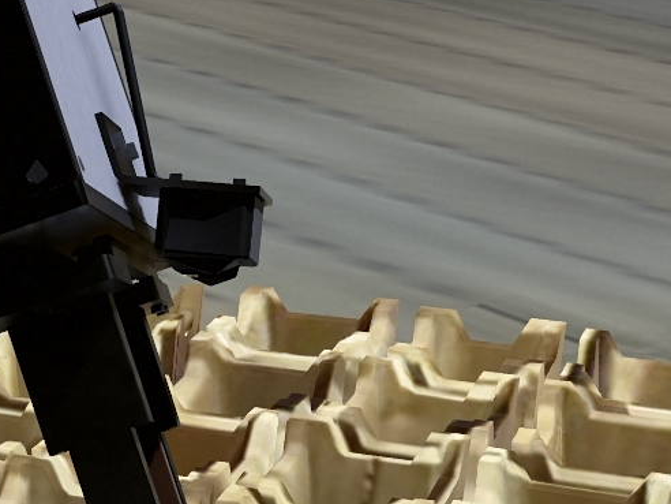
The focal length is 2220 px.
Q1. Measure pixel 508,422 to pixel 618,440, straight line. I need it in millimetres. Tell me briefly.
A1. Roughly 58mm.

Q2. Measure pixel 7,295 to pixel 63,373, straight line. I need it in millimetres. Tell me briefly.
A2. Roughly 27mm.

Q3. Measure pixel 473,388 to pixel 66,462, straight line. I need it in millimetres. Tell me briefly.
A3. Roughly 240mm.

